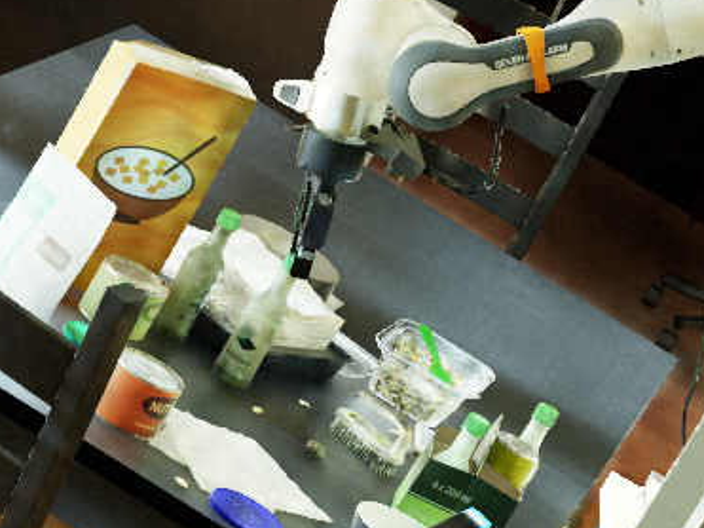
The distance from the camera to point (555, 500) is 4.70 m.
The distance from the camera to the napkin at (219, 466) is 4.14 m.
The distance from the camera to the bottle at (200, 268) is 4.44 m.
The distance from the camera to point (446, 306) is 5.25 m.
